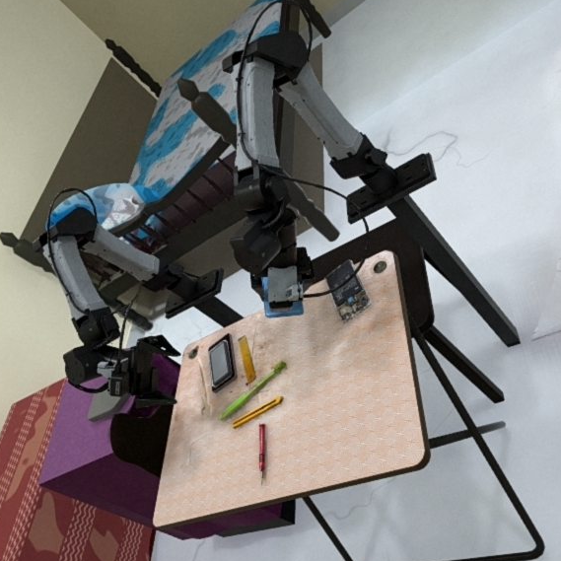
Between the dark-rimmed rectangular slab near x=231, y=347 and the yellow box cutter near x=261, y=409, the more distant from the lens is the dark-rimmed rectangular slab.
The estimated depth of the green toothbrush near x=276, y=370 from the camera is 1.089m.
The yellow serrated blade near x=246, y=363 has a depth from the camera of 1.179m.
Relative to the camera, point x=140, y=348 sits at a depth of 1.055m.
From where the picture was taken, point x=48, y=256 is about 1.139m away.
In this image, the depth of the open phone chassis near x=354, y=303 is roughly 1.057m.
